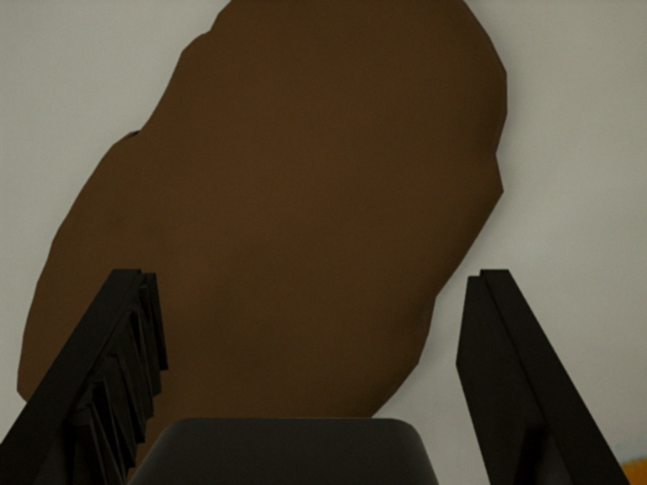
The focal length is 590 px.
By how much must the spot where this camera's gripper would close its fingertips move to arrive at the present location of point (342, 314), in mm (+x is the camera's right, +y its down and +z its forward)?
(8, 2, 28)

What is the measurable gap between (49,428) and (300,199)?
0.318 feet

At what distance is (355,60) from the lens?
0.554 ft

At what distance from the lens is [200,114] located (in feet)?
0.601

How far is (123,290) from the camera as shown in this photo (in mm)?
129

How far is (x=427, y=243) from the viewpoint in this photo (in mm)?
171

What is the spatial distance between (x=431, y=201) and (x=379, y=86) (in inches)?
1.41

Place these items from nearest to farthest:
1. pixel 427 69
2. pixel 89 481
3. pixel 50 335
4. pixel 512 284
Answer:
pixel 89 481
pixel 512 284
pixel 427 69
pixel 50 335

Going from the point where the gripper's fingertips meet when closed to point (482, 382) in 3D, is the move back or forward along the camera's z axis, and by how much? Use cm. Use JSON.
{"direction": "back", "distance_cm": 1.9}

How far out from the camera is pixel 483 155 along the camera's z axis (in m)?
0.174

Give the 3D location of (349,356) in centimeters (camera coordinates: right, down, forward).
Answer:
(0.7, 3.3, 16.9)

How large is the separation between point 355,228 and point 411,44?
0.054 meters

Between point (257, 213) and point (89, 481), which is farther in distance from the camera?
point (257, 213)

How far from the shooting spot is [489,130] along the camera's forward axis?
17.3 centimetres

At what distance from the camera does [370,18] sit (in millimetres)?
166

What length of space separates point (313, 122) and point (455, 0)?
0.054 meters

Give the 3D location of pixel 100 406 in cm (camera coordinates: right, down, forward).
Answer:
(-3.9, 2.9, 10.4)

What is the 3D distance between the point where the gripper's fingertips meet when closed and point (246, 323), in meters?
0.034

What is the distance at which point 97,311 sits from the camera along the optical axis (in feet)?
0.399

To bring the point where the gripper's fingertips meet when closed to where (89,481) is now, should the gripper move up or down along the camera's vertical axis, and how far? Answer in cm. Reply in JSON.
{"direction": "down", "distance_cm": 2.3}

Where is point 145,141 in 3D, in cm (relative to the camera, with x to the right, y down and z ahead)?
(-5.7, -3.3, 19.0)

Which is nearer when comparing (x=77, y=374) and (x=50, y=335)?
(x=77, y=374)

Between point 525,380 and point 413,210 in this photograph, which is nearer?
point 525,380

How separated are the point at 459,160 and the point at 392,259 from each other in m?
0.035

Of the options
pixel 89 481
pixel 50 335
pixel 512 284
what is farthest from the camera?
pixel 50 335

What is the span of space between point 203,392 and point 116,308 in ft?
0.190

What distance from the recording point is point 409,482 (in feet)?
0.136
